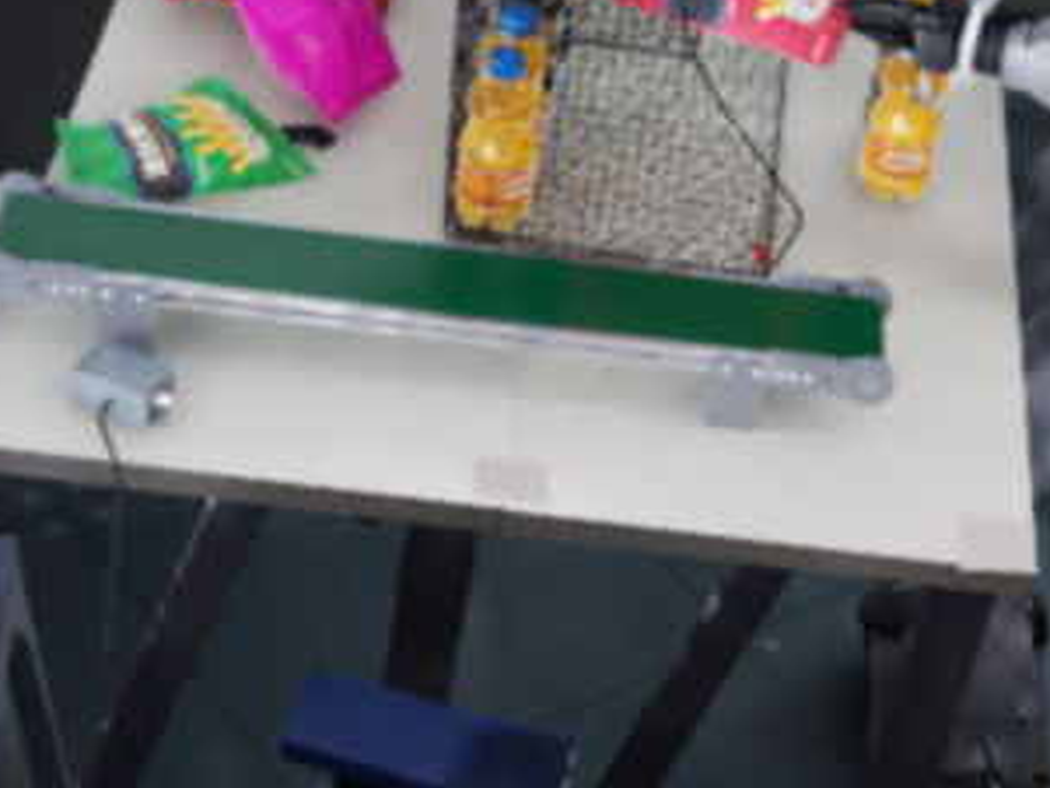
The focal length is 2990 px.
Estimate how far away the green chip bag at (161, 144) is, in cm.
251.0
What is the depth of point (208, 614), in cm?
230.4
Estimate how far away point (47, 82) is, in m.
3.494
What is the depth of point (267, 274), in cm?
223.5
